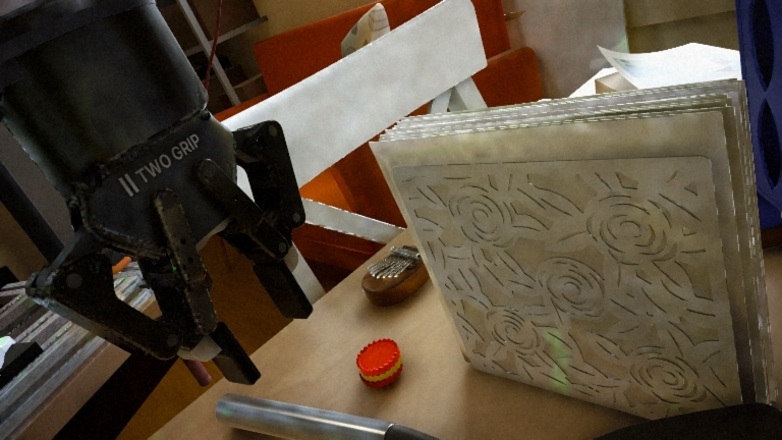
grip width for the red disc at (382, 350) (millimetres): 31
